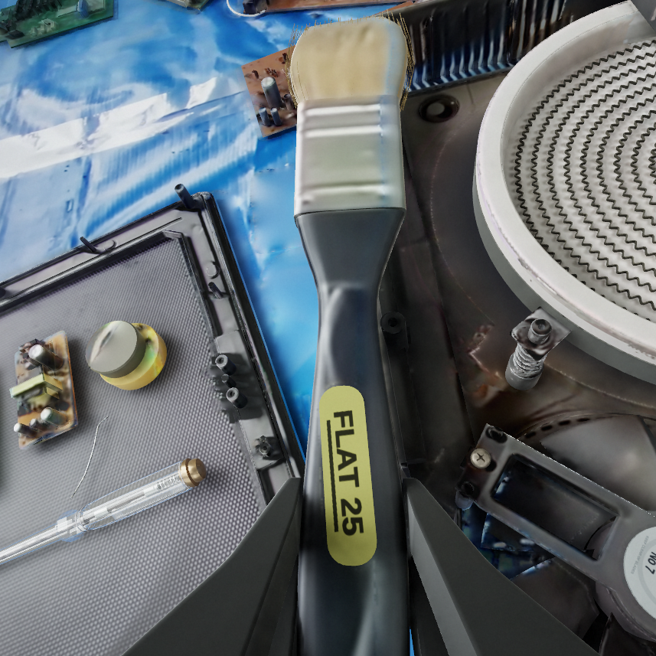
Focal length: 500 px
Operator: Tell which is farther away: the paint brush at (341, 638) or the spot at (222, 52).
Robot: That's the spot at (222, 52).
Operator: Tell which is farther away: the spot at (652, 445) or the short round container at (117, 353).
Robot: That's the short round container at (117, 353).
Operator: Tell which is farther away: the clear screwdriver at (134, 494) or the small brown circuit board at (50, 375).
Robot: That's the small brown circuit board.
Operator: Tell which is farther away: the spot at (331, 36) or the spot at (412, 175).
Robot: That's the spot at (412, 175).
Operator: Tell which is farther away: the spot at (171, 295) or the spot at (471, 611).
Robot: That's the spot at (171, 295).
